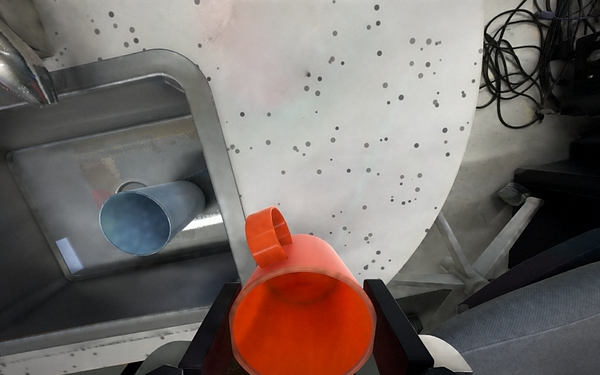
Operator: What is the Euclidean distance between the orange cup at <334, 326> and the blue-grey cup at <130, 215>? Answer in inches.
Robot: About 6.8 inches
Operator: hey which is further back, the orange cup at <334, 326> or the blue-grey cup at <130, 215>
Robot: The blue-grey cup
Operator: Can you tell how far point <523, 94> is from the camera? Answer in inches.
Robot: About 24.8 inches
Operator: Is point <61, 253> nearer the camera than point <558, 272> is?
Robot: Yes
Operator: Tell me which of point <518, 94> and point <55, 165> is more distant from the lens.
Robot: Point <518, 94>
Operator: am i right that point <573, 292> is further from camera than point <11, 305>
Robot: Yes
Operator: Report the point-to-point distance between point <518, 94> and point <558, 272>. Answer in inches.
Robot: About 22.3 inches
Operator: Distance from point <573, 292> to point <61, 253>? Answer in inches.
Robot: About 25.4 inches
